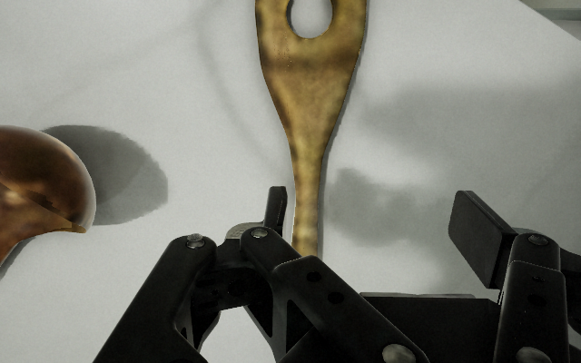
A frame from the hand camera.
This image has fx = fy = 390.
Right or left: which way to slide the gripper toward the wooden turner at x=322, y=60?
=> Left
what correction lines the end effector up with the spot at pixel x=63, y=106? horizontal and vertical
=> 16.7 centimeters left / 2.5 centimeters up
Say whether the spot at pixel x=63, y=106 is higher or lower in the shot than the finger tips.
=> Higher
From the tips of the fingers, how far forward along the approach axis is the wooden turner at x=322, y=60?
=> 7.1 centimeters
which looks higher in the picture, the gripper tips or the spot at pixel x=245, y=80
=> The spot at pixel x=245, y=80
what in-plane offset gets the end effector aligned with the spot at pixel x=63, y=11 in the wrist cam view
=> 15.6 centimeters left / 7.6 centimeters up
